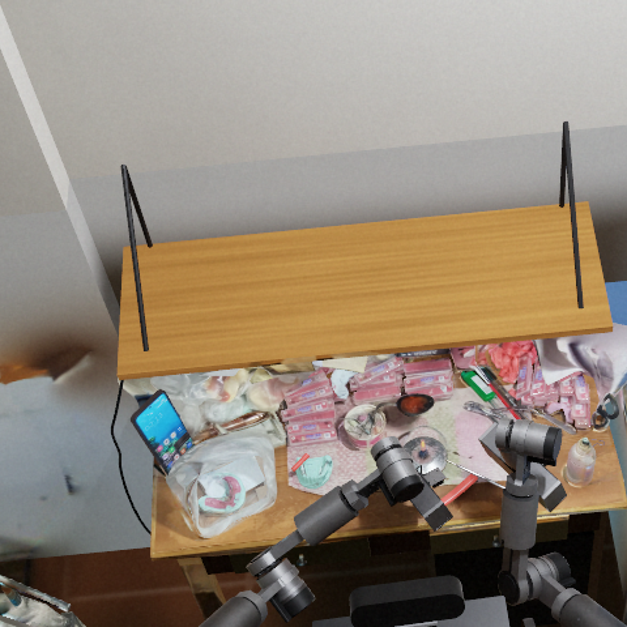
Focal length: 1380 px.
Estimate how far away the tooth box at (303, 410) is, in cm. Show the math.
Actual size ≈ 9.0 cm
Edge pixels: (282, 415), (327, 405)
Size in pixels = √((327 - 282)² + (415 - 405)²) = 46 px
Depth = focal length × actual size / size in pixels = 1380 × 9.0 / 46 = 270.0 cm
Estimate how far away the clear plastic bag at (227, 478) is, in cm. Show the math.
Actual size ≈ 19.5 cm
Edge pixels: (181, 504), (274, 453)
Size in pixels = √((274 - 181)² + (504 - 453)²) = 106 px
Depth = focal length × actual size / size in pixels = 1380 × 19.5 / 106 = 253.9 cm
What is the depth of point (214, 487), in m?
2.60
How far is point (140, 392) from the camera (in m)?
2.65
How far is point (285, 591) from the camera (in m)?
2.27
